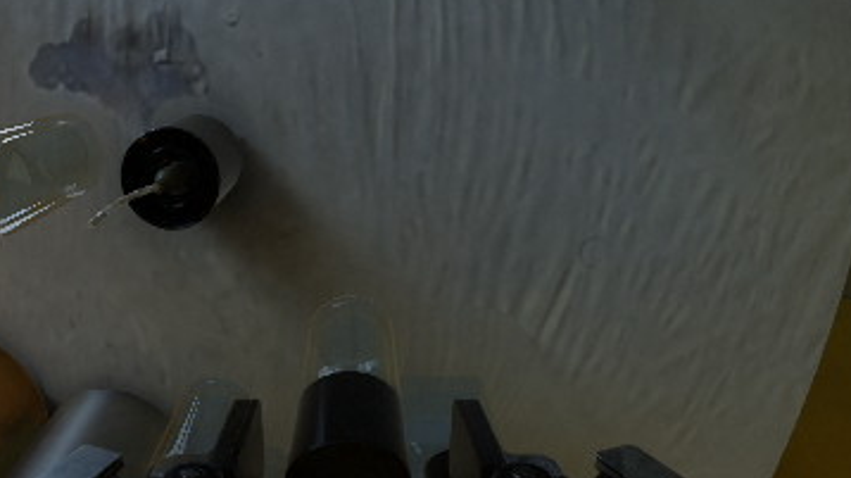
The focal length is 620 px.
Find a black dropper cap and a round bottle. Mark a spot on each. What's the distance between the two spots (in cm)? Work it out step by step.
Black dropper cap: at (179, 179), depth: about 18.0 cm
Round bottle: at (367, 346), depth: about 19.0 cm
Gap in the image plane: about 7.6 cm
Depth gap = 19.0 - 18.0 = 1.0 cm
Total distance = sqrt(gap in the image plane^2 + depth gap^2) = sqrt(7.6^2 + 1.0^2) = 7.7 cm
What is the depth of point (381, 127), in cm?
21.4
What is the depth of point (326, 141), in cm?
21.5
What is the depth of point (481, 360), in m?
0.237
